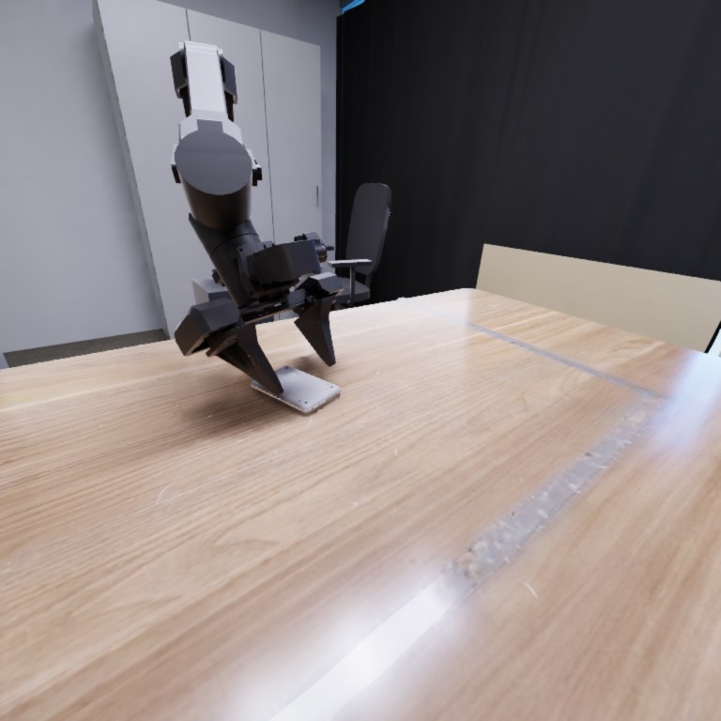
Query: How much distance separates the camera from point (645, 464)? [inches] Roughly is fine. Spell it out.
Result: twelve inches
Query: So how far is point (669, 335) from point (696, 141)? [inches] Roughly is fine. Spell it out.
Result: twenty-eight inches
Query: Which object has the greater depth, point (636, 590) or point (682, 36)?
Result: point (682, 36)
